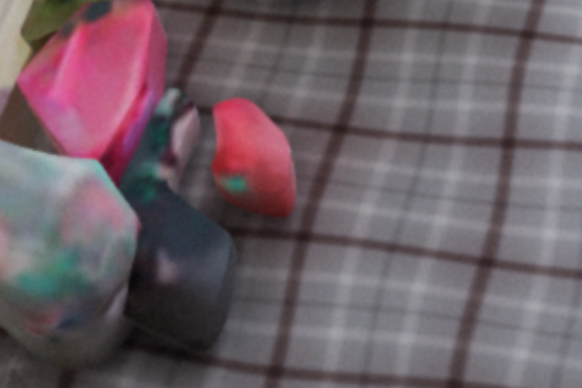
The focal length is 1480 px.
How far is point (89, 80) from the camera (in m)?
0.64
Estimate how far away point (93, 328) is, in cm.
58.3
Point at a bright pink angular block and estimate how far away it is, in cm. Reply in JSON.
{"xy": [113, 48], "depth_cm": 65.7}
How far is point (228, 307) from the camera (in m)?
0.61
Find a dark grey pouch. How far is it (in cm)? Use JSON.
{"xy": [176, 255], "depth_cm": 59.7}
